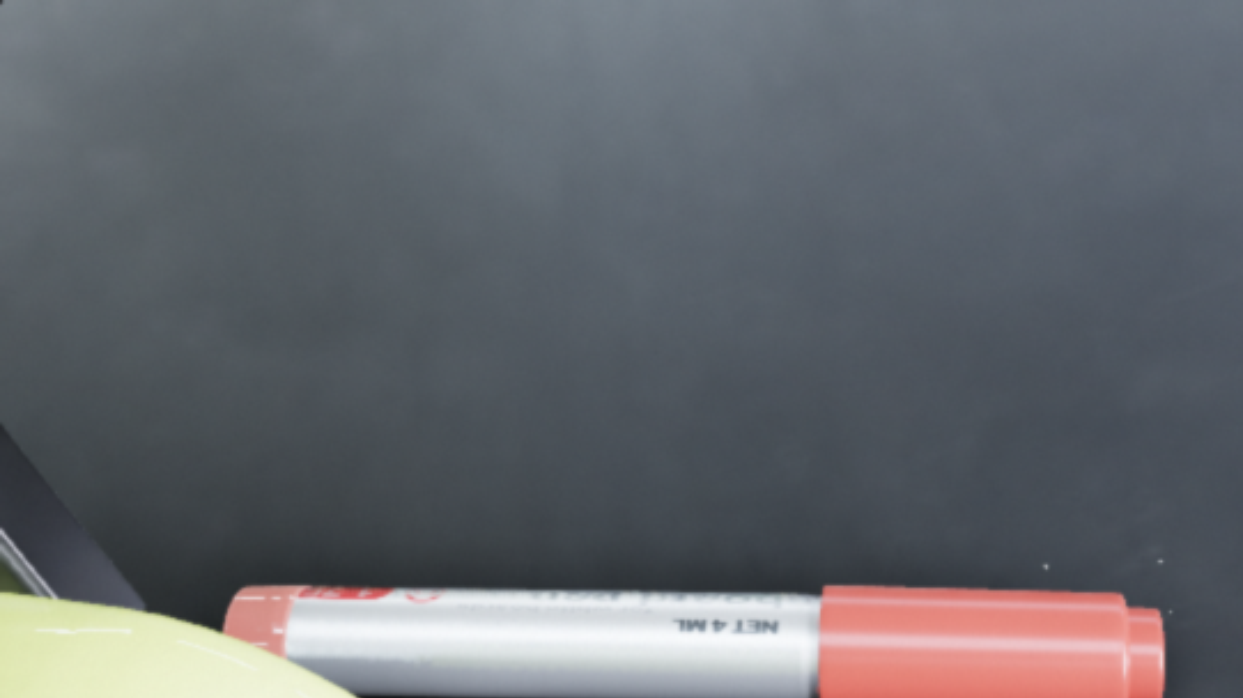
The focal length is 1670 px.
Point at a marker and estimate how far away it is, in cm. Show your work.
Pixel: (570, 644)
Endpoints: (521, 697), (523, 590)
Size in the image = √((523 − 521)² + (697 − 590)²) = 107 px
Physical size ≈ 1.6 cm
Depth = focal length × physical size / size in the image = 1670 × 1.6 / 107 = 25.0 cm
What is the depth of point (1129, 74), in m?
0.411
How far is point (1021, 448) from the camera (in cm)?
29.8
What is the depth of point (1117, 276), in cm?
34.0
